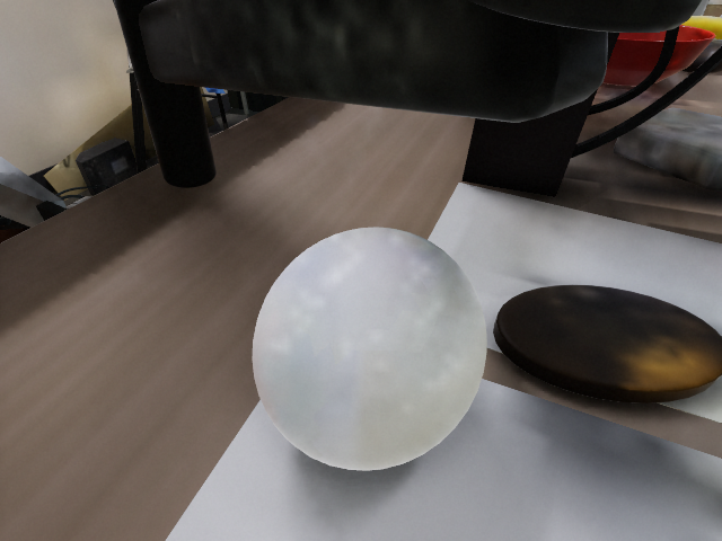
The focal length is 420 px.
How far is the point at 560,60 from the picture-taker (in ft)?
0.252

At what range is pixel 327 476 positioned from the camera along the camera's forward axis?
12.5 centimetres

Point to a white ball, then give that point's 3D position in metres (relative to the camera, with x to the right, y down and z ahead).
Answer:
[412, 334], at (0.012, 0.015, 0.096)

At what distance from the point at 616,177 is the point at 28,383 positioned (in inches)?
13.48

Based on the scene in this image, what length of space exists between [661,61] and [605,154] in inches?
4.49

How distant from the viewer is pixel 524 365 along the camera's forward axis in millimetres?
153

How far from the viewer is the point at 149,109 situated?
25.0 cm

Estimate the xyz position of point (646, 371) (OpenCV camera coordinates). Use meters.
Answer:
(0.098, 0.035, 0.144)

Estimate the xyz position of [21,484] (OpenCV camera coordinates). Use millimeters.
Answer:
(-101, 64, 125)

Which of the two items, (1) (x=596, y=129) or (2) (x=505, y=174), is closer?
(2) (x=505, y=174)

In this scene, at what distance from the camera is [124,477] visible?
0.414 ft

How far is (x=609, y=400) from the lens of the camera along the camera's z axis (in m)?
0.145

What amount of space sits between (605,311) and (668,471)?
6.1 cm

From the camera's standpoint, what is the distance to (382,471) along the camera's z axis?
126 mm

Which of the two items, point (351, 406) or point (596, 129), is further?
point (596, 129)

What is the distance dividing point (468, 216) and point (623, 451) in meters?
0.146

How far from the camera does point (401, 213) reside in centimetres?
25.1

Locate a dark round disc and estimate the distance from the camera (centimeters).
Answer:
(636,349), 15.1 centimeters

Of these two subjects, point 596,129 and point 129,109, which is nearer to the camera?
point 596,129
